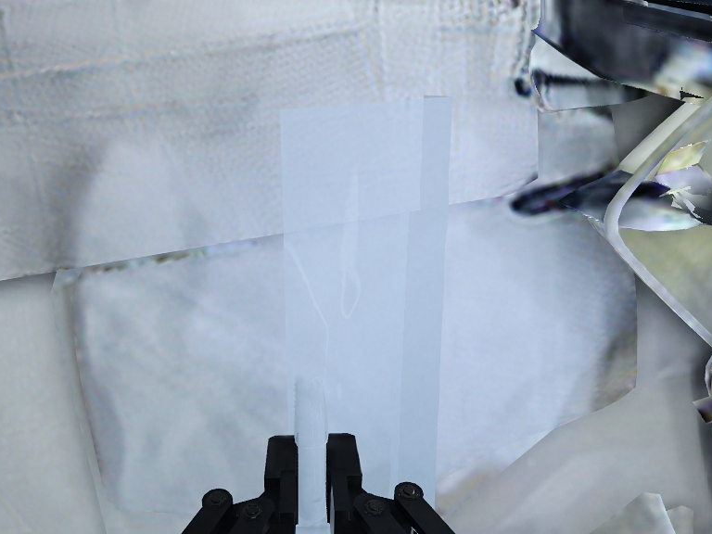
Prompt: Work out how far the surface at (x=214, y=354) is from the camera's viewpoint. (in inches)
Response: Estimated at 8.5 inches.

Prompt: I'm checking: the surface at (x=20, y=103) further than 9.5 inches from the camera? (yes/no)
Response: No.

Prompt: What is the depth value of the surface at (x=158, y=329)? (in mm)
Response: It's roughly 210 millimetres from the lens.

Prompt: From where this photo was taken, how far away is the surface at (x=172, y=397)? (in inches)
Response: Somewhere near 8.4 inches.

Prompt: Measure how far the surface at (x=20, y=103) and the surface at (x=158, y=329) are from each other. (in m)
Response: Somewhere around 0.092 metres.

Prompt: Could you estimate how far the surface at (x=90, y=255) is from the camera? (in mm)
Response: Somewhere near 195 millimetres.

